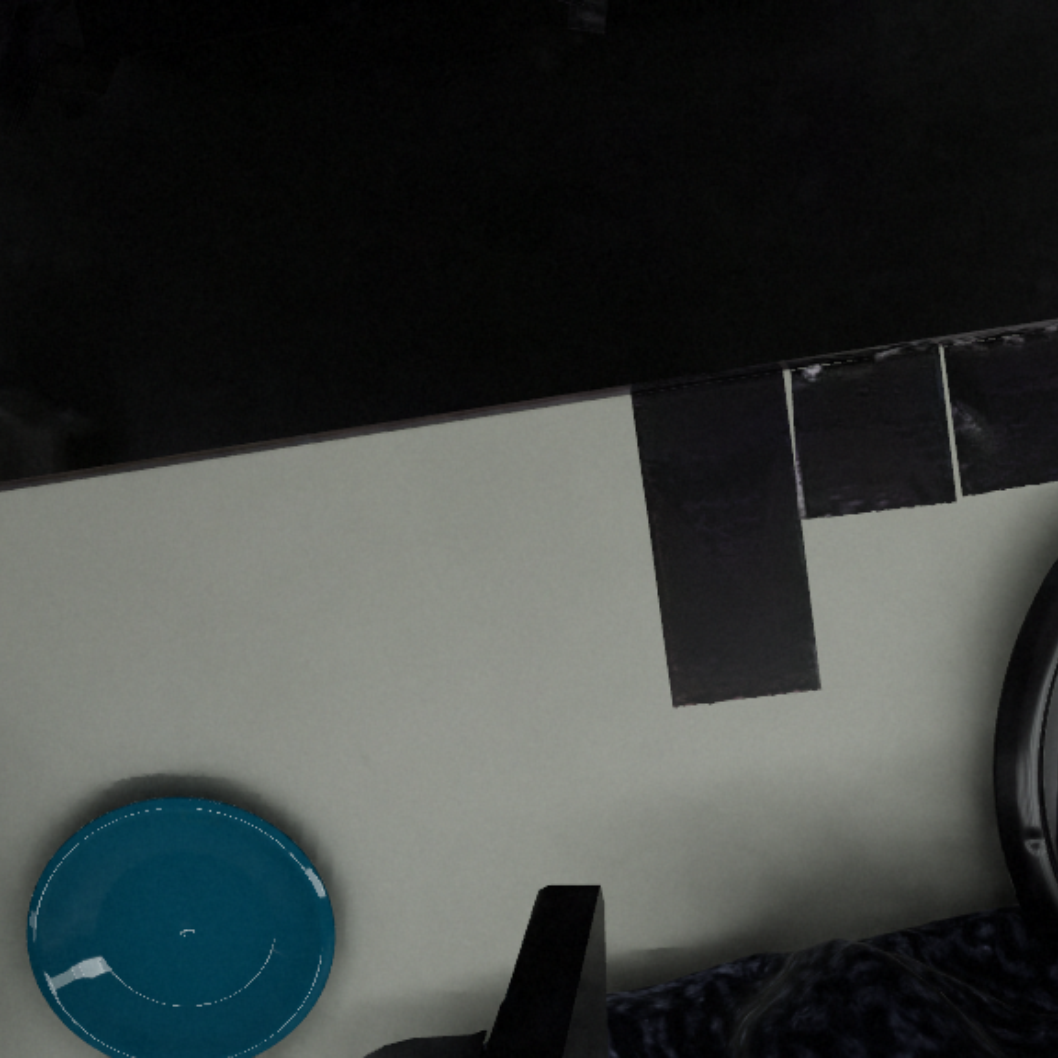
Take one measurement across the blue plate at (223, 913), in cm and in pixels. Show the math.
True size ≈ 10.0 cm
Edge pixels: (25, 927), (336, 927)
Size in pixels = 336 - 25 = 311 px
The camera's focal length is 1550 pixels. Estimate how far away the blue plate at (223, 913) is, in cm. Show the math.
Distance = focal length × true size / size in pixels = 1550 × 10.0 / 311 = 49.8 cm
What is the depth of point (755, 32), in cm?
121.2
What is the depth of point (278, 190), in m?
1.223
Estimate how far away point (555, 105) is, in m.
1.218
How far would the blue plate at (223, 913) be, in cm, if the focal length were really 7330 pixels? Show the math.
Distance = focal length × true size / size in pixels = 7330 × 10.0 / 311 = 235.7 cm
